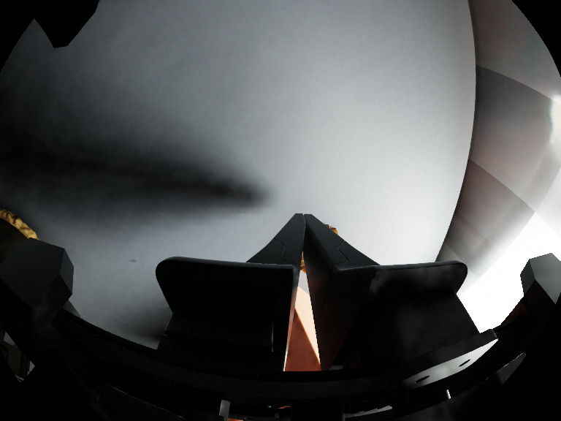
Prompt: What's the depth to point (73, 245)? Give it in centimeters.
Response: 8.5 cm.

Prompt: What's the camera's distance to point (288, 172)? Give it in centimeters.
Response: 10.9 cm.

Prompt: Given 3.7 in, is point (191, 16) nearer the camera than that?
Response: Yes.

